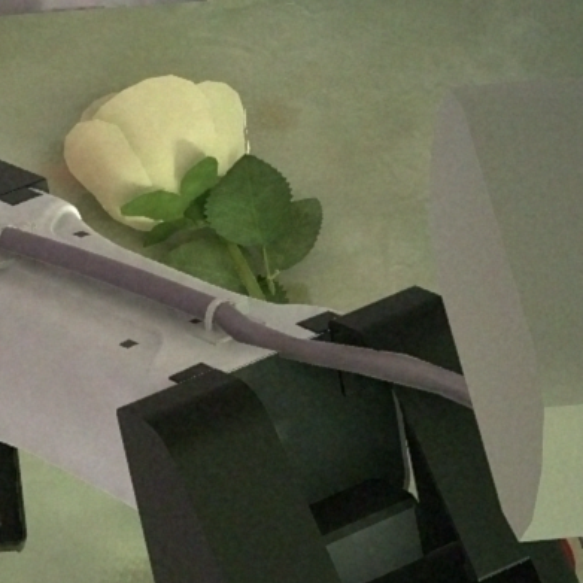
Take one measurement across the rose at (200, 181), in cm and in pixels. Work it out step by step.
Actual size ≈ 9.8 cm
Endpoints: (112, 92), (287, 268)
Size in the image = √((287 − 112)² + (268 − 92)²) = 248 px
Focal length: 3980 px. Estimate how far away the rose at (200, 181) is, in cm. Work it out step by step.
Distance from the camera = focal length × actual size / size in the image = 3980 × 9.8 / 248 = 157.3 cm
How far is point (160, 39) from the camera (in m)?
1.67
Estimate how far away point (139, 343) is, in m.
1.04
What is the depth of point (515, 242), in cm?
31.4
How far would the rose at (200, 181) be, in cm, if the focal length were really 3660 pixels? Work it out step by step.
Distance from the camera = focal length × actual size / size in the image = 3660 × 9.8 / 248 = 144.6 cm
